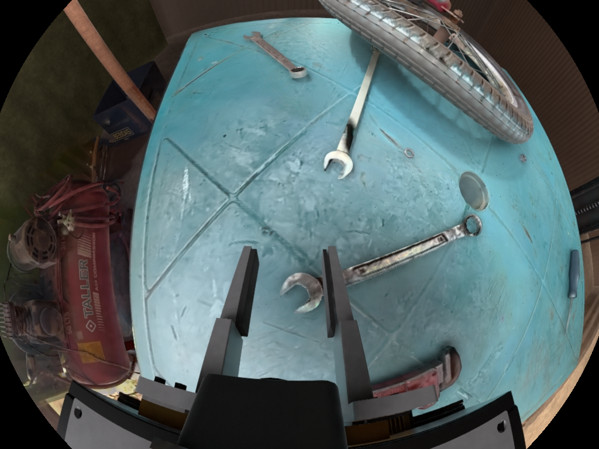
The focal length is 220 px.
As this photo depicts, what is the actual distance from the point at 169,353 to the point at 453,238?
11.38 inches

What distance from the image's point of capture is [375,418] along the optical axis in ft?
0.16

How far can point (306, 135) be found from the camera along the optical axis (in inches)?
8.32

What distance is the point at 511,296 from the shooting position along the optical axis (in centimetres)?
16.5

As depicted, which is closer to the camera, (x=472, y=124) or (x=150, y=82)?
(x=472, y=124)

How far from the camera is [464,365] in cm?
14.9

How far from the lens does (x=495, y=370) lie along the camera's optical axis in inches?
5.60

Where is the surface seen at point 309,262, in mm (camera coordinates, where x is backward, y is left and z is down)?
(-179, -8, 31)

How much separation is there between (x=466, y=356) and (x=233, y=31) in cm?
58.8

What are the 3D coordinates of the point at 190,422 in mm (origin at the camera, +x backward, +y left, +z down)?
(-19, 15, 28)

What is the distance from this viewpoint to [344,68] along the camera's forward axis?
0.802 feet

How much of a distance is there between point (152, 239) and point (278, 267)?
129 mm

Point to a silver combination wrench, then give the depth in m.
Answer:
(422, 248), 0.174 m

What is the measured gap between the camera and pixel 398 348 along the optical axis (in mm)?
158

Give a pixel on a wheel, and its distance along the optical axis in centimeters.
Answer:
(433, 64), 13.0 centimeters

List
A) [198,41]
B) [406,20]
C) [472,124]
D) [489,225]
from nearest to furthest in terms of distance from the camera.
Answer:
[406,20], [489,225], [472,124], [198,41]

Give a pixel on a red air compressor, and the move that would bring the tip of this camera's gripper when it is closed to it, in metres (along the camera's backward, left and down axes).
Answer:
(83, 313), offset (-0.342, 0.756, 0.297)

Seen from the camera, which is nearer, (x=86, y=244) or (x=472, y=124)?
(x=472, y=124)

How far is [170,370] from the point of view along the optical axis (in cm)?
15.0

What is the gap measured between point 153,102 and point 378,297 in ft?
5.14
